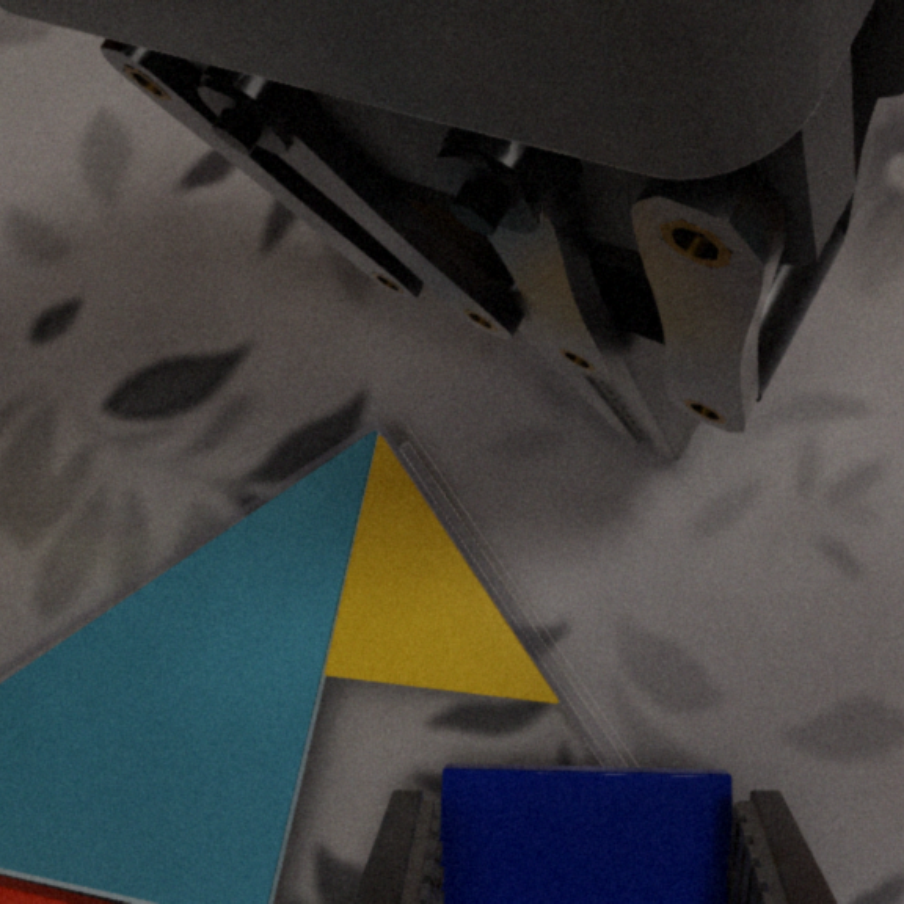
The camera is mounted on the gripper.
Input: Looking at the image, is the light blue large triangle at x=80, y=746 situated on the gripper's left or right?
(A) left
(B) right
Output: A
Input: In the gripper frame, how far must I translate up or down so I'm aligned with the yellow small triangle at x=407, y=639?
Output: Up by 16 millimetres.
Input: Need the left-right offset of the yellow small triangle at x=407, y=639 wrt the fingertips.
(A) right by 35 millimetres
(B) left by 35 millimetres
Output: B
